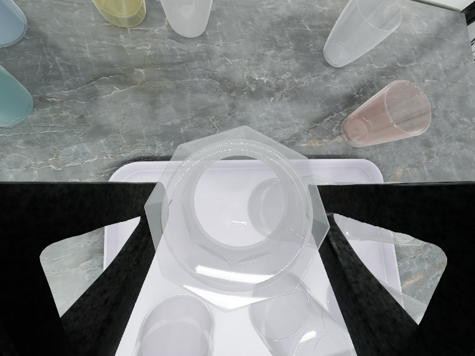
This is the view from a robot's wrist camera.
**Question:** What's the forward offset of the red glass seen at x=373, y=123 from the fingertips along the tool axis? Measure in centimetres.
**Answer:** The red glass seen at x=373, y=123: 16.0 cm.

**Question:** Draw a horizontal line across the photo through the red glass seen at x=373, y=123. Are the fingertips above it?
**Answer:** No.

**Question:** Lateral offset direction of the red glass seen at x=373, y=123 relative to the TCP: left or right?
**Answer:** Pretty sure it's right.

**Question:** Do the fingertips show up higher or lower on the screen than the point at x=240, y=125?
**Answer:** In the picture, the fingertips appear lower than the point at x=240, y=125.

